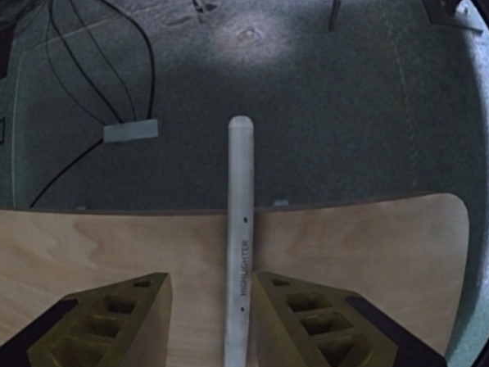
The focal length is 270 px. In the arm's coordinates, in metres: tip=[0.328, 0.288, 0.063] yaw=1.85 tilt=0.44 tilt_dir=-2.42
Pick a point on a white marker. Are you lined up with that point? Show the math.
White marker: at (237, 206)
Spot straight below the gripper: (228, 249)
Offset right in the picture ≈ 0.005 m
Offset up in the picture ≈ 0.024 m
Picture right, in the arm's axes = (cos(yaw), sin(yaw)) = (cos(1.85), sin(1.85)) = (-0.276, 0.961)
Picture up, in the arm's axes = (-sin(yaw), cos(yaw)) = (-0.961, -0.276)
Move = offset right · picture right + offset up · picture up = 0.005 · (-0.276, 0.961) + 0.024 · (-0.961, -0.276) = (-0.024, -0.002) m
Goal = tip + move = (0.328, 0.288) + (-0.024, -0.002) = (0.304, 0.286) m
Distance to move = √((-0.024)² + (-0.002)²) = 0.024 m
Lined up (within 0.02 m)? 0.024 ≥ 0.02, so no
